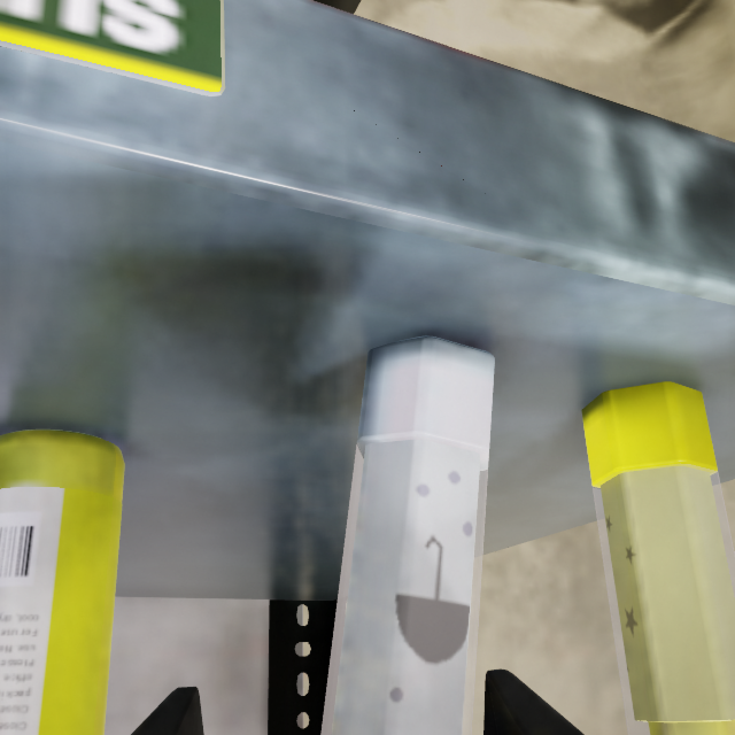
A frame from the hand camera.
Q1. What distance separates the white glue stick at (457, 374) from the camera in inches?
A1. Approx. 5.0 in

Q2. Estimate how far from the lens the spot at pixel (279, 601) is. (in inches)
A2. Approx. 18.2 in

Q3. Need the farther of the spot at pixel (38, 594) and the spot at pixel (271, 608) from the camera.
A3. The spot at pixel (271, 608)

Q4. Compute the depth of the yellow glue stick at (610, 431) in camera coordinates. (in inches)
A4. Approx. 6.0 in

Q5. In the actual world, the white glue stick at (457, 374) is how far from the yellow glue stick at (610, 431) in inches?
A5. Approx. 1.7 in

Q6. What depth does the camera see the spot at pixel (275, 664) at in inches?
A6. Approx. 17.7 in

Q7. Using depth, how far is the spot at pixel (604, 392) from the spot at pixel (44, 672) in inches?
A7. Approx. 4.6 in

Q8. distance from camera to the spot at pixel (604, 392) in inches?
A8. Approx. 6.1 in

